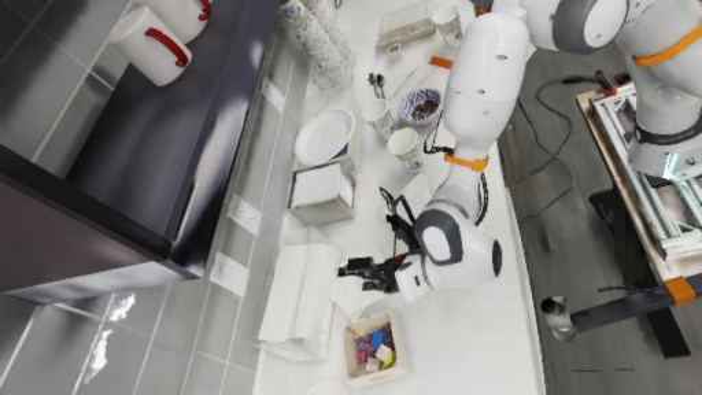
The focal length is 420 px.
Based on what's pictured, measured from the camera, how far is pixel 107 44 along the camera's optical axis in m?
0.819

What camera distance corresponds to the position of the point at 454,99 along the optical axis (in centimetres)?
64.0

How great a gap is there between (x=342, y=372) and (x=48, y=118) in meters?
0.792

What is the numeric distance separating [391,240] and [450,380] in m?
0.384

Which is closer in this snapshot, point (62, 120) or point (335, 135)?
point (62, 120)

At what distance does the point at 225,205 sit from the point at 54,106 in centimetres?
41.0

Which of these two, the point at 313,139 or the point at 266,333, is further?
the point at 313,139

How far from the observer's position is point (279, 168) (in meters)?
1.265

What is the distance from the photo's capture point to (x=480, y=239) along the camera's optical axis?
0.753m

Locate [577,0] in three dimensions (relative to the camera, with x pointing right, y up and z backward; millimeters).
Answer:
(289, 250, -534)

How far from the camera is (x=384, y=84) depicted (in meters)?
1.510

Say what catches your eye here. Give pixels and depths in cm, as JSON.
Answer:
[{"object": "patterned paper bowl", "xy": [406, 117], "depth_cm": 133.2}, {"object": "mug", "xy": [140, 32], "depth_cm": 63.3}, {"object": "clear plastic bin", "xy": [331, 98], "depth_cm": 146.6}, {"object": "wooden box", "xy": [366, 324], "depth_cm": 100.8}, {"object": "white paper plate", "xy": [331, 133], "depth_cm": 133.8}]

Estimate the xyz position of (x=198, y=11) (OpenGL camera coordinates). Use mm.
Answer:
(-272, 330, -747)

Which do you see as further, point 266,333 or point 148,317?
point 266,333

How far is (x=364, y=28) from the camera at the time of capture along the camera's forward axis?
1.773 metres

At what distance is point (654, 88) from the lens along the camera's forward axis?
837 mm

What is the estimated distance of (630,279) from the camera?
58.18 inches

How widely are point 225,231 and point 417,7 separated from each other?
3.571 feet
